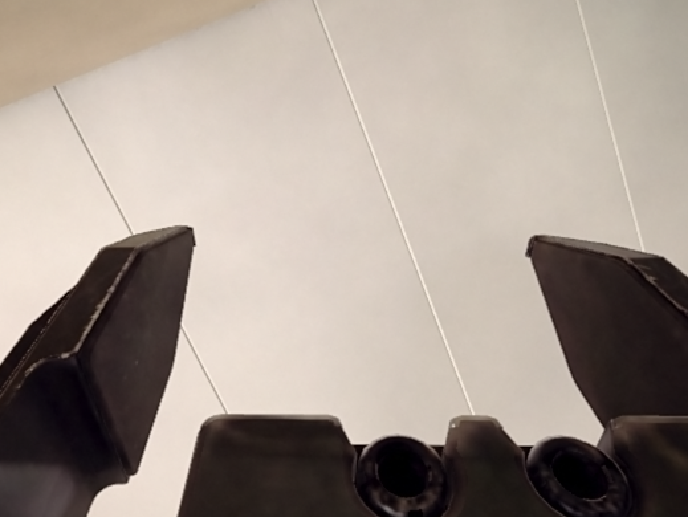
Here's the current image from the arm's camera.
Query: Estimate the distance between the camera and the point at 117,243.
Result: 3 inches.
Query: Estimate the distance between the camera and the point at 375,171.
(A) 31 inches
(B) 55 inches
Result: (A) 31 inches
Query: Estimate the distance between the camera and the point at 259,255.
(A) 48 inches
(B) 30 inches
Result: (B) 30 inches
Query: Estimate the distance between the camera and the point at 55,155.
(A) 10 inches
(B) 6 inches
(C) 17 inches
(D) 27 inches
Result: (D) 27 inches
